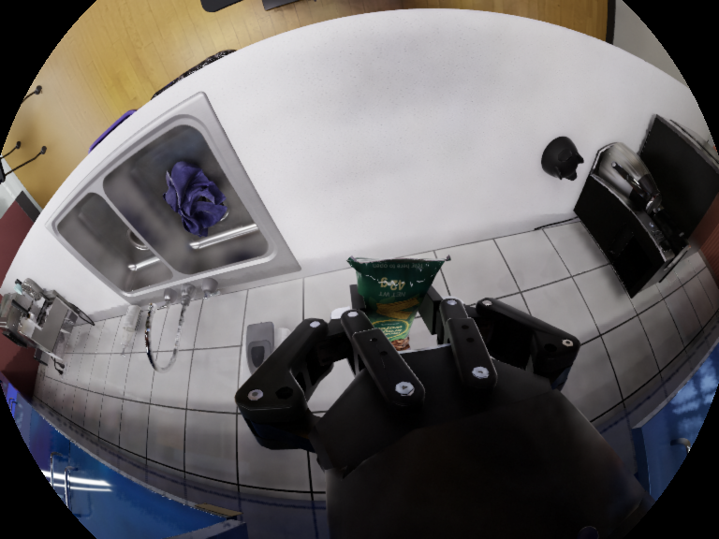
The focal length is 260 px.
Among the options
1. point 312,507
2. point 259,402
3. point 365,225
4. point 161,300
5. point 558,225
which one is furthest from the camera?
point 161,300

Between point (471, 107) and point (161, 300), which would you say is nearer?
point (471, 107)

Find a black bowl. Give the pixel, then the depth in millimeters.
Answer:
[560,165], 462 millimeters

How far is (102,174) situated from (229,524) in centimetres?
73.2

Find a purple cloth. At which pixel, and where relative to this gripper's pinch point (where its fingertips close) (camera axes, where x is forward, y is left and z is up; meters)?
(178, 197), offset (0.386, 0.501, 0.207)

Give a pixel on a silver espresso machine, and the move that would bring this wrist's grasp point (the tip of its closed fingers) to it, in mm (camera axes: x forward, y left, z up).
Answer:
(68, 312), offset (558, 1553, -208)

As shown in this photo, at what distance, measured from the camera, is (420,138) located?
46.8 centimetres

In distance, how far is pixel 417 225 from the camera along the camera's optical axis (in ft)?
2.183

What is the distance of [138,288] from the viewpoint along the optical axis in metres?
0.745

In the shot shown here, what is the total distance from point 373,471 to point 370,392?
39 millimetres

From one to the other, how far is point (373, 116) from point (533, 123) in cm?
36.9

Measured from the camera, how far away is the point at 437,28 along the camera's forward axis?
11.27 inches

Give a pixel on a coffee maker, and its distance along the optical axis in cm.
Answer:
(630, 255), 42.5 cm

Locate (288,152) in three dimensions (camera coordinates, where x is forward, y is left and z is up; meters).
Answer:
(0.463, 0.139, 0.231)

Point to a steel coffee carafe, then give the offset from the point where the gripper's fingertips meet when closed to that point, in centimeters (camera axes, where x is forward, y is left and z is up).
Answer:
[628,179], offset (20.1, -66.3, 24.5)

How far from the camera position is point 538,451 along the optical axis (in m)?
0.026

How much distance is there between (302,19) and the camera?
0.742m

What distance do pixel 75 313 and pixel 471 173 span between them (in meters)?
1.867

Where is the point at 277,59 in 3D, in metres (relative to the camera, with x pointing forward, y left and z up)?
(0.314, 0.135, 0.345)

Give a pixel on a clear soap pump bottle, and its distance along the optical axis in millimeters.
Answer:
(131, 313), 781 millimeters

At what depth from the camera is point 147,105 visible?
1.004ft

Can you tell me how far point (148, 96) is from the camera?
0.828 m

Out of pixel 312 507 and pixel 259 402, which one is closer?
pixel 259 402
